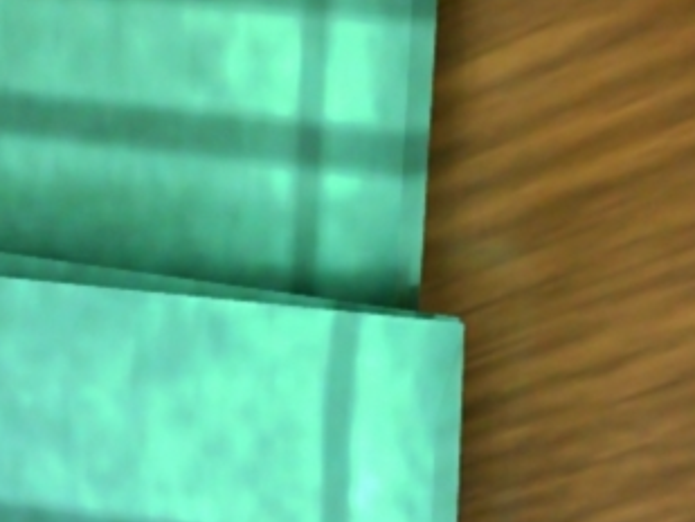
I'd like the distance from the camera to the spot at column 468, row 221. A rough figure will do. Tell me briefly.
Maybe 12cm.
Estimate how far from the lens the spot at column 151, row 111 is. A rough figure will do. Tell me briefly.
About 12cm.
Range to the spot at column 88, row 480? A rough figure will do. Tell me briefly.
Somewhere near 11cm.
